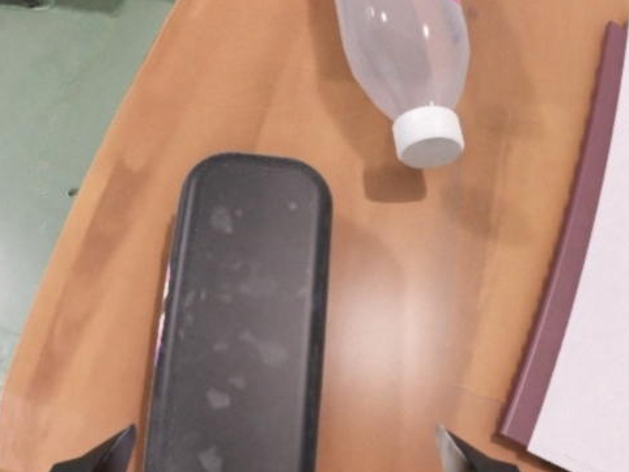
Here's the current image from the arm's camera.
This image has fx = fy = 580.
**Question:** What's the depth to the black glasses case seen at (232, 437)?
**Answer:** 0.190 m.

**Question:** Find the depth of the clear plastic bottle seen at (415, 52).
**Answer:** 0.246 m.

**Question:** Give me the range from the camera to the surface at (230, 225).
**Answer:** 0.221 m.

